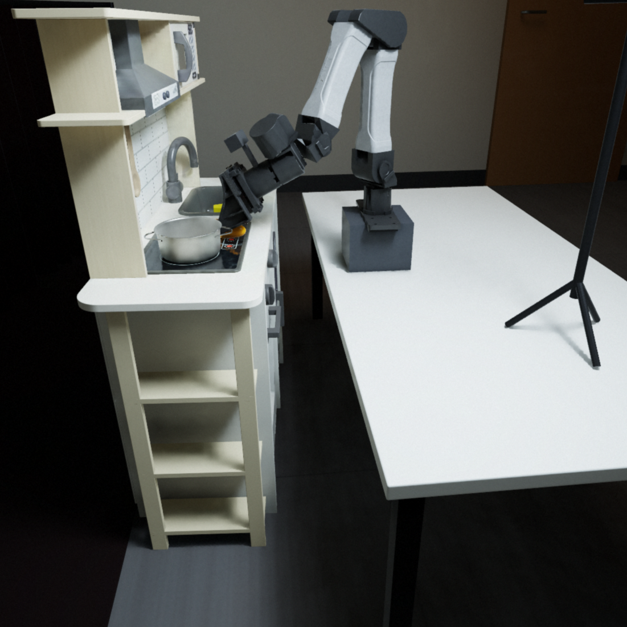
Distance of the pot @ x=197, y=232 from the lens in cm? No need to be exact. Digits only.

108

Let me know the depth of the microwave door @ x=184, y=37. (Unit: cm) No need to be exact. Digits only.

110

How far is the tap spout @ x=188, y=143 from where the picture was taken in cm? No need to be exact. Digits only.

138

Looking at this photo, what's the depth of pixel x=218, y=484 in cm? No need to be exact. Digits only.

117

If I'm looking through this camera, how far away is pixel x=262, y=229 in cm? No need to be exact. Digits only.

117

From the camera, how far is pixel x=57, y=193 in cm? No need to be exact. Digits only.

242

